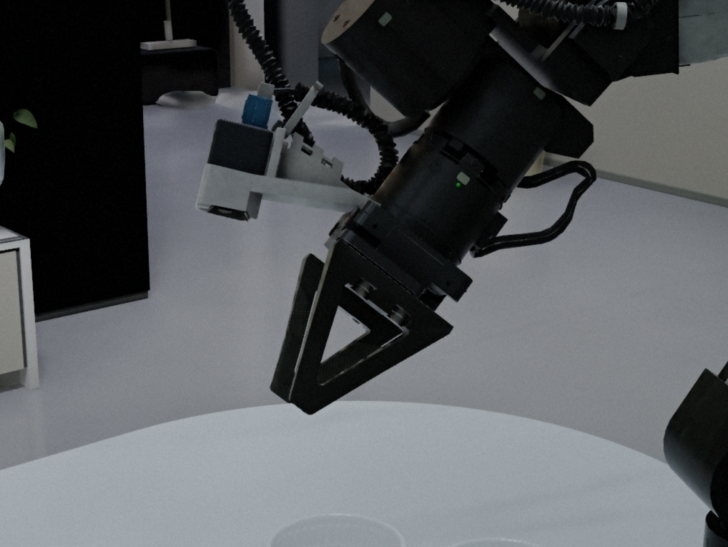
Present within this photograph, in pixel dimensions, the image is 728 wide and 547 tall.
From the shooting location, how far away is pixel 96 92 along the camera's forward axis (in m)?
2.55

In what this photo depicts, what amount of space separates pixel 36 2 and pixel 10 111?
203 millimetres

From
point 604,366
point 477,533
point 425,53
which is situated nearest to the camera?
point 425,53

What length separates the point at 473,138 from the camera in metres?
0.67

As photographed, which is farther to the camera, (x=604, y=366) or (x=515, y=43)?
(x=604, y=366)

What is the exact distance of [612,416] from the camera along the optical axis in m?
2.15

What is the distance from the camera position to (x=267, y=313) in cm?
264.9

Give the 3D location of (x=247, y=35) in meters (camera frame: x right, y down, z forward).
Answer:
(-0.060, -0.121, 0.679)

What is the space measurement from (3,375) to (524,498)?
1.43 meters

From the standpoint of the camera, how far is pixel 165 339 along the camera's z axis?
2500 millimetres

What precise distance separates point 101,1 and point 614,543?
1.85m

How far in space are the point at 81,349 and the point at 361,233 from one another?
1879mm

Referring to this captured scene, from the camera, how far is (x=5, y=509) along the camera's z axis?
996 millimetres

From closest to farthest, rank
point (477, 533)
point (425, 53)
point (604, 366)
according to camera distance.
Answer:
point (425, 53)
point (477, 533)
point (604, 366)

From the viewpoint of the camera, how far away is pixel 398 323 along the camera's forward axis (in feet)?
2.04

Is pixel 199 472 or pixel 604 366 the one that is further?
pixel 604 366

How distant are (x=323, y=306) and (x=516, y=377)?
1732 mm

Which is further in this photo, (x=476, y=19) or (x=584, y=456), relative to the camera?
(x=584, y=456)

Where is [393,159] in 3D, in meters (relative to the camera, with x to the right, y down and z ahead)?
(0.016, -0.060, 0.704)

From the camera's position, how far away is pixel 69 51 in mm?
2499

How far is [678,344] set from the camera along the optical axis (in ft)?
8.19

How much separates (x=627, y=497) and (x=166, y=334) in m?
1.61

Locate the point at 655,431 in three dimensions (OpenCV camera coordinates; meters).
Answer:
(0.463, 0.250, 2.097)
